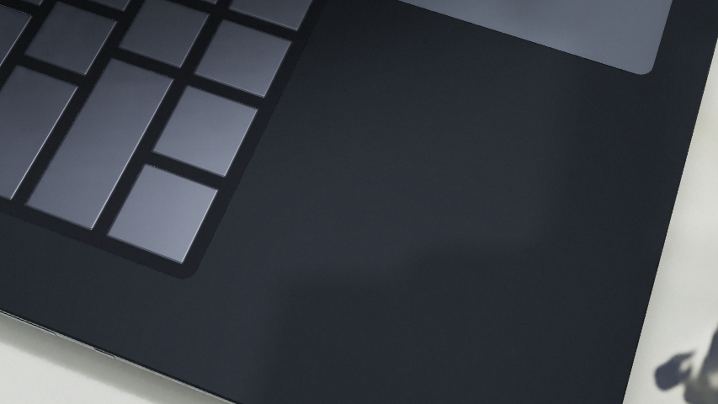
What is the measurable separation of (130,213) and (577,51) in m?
0.100

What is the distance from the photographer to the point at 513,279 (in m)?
0.173

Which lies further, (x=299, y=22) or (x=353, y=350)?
(x=299, y=22)

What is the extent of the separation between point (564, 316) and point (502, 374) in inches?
0.66

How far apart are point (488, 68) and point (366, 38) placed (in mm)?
27

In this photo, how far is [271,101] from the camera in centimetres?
18.9

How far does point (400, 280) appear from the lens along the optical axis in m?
0.172

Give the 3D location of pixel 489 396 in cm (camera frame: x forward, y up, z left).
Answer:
(16.3, -3.5, -2.3)

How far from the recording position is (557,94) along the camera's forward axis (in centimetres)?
19.2

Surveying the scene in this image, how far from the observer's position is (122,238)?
6.82 inches

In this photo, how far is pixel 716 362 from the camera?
18.0 centimetres

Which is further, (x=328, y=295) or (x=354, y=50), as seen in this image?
(x=354, y=50)

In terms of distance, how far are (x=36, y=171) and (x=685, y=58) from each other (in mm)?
138

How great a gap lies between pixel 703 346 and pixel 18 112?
146 millimetres

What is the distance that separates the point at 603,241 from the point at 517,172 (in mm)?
22

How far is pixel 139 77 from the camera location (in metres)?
0.190

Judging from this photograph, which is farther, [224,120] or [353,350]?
[224,120]

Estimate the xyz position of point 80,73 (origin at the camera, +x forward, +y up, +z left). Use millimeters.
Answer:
(190, 27, 59)

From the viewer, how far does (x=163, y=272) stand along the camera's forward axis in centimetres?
17.1

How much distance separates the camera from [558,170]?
0.604ft

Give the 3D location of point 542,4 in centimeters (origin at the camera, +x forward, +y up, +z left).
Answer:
(20.2, 4.3, -4.0)
